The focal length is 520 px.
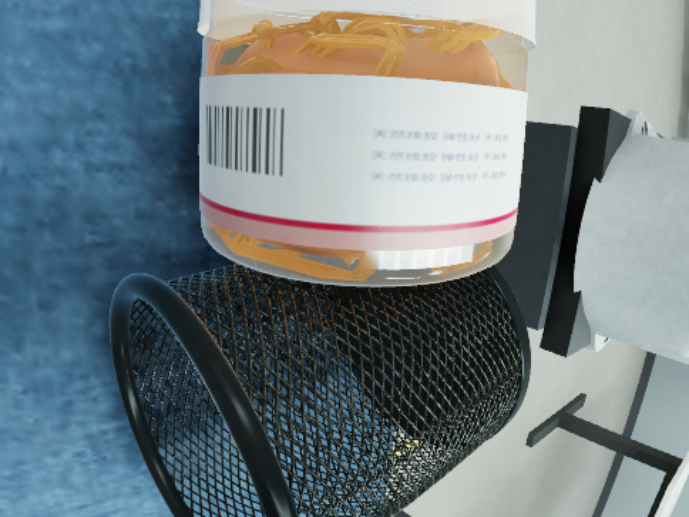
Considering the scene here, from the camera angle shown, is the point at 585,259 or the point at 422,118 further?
the point at 585,259

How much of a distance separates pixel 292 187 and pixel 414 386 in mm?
108

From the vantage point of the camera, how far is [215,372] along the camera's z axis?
0.087m

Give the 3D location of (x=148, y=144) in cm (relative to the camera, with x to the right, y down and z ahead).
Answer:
(-5.7, -3.2, 13.9)

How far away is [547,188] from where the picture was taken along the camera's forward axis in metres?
0.322

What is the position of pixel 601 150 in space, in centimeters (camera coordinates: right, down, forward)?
(16.6, -6.8, 29.9)

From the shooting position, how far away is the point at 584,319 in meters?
0.335

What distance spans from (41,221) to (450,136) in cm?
10.8

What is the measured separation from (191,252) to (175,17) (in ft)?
0.235

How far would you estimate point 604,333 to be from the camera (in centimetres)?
34.5

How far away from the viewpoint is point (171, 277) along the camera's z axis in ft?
0.507

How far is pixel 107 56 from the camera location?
4.87 inches

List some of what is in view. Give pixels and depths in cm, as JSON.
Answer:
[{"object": "black mesh pencil cup", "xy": [406, 361], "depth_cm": 18.1}]

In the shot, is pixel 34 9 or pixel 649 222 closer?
pixel 34 9

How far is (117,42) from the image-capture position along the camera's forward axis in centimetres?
12.4

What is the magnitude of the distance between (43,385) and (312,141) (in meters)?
0.111

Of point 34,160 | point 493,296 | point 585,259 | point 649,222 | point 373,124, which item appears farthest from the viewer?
point 585,259

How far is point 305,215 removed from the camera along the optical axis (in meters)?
0.099
